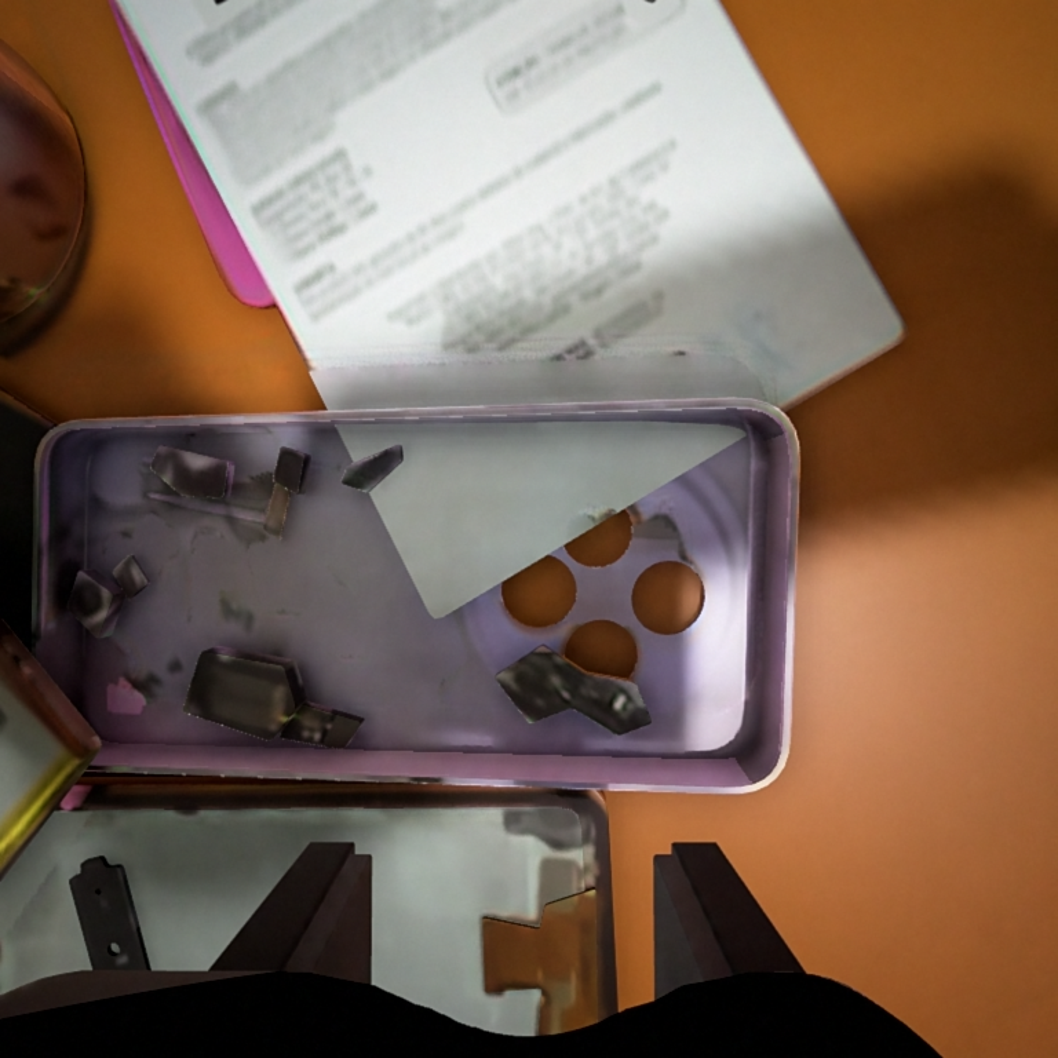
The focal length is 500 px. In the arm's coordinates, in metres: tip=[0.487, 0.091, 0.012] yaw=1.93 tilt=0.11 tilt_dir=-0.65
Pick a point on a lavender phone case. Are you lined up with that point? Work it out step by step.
Lavender phone case: at (382, 672)
Where the gripper would land: (539, 760)
Error right in the picture: about -0.040 m
Error up in the picture: about 0.022 m
Picture right, in the arm's axes = (cos(yaw), sin(yaw)) = (cos(1.93), sin(1.93)) = (-0.352, 0.936)
Picture up, in the arm's axes = (-sin(yaw), cos(yaw)) = (-0.936, -0.352)
Move = error right * picture right + error up * picture up = -0.040 * (-0.352, 0.936) + 0.022 * (-0.936, -0.352) = (-0.007, -0.045) m
Goal = tip + move = (0.487, 0.091) + (-0.007, -0.045) = (0.480, 0.046) m
Distance to move = sqrt((-0.007)^2 + (-0.045)^2) = 0.046 m
Lined up (within 0.02 m)? 0.046 >= 0.02, so no
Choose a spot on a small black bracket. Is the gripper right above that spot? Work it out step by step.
Small black bracket: at (99, 911)
Where the gripper would land: (539, 760)
Error right in the picture: about -0.112 m
Error up in the picture: about -0.040 m
Picture right, in the arm's axes = (cos(yaw), sin(yaw)) = (cos(1.93), sin(1.93)) = (-0.352, 0.936)
Picture up, in the arm's axes = (-sin(yaw), cos(yaw)) = (-0.936, -0.352)
Move = error right * picture right + error up * picture up = -0.112 * (-0.352, 0.936) + (-0.040) * (-0.936, -0.352) = (0.077, -0.091) m
Goal = tip + move = (0.487, 0.091) + (0.077, -0.091) = (0.564, 0.000) m
Distance to move = sqrt(0.077^2 + (-0.091)^2) = 0.119 m
Lined up (within 0.02 m)? 0.119 >= 0.02, so no
